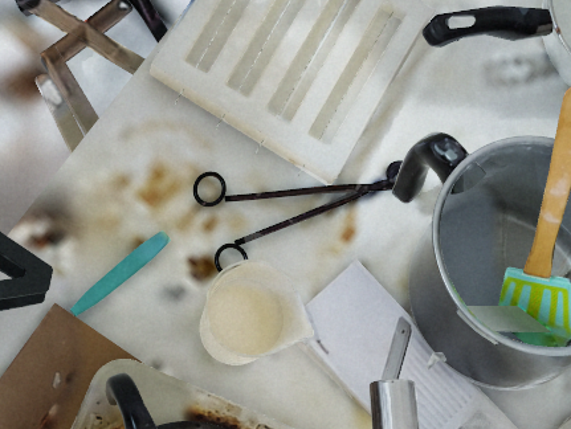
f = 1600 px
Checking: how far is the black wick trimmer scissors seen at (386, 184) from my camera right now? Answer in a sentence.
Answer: The black wick trimmer scissors seen at (386, 184) has a depth from the camera of 133 centimetres.
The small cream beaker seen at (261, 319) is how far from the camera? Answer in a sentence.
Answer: Seen from the camera, the small cream beaker seen at (261, 319) lies at a depth of 125 centimetres.
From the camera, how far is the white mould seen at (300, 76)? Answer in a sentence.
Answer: The white mould seen at (300, 76) sits 134 centimetres from the camera.
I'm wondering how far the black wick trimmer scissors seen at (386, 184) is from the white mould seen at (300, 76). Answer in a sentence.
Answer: Between the white mould seen at (300, 76) and the black wick trimmer scissors seen at (386, 184), the distance is 12 centimetres.
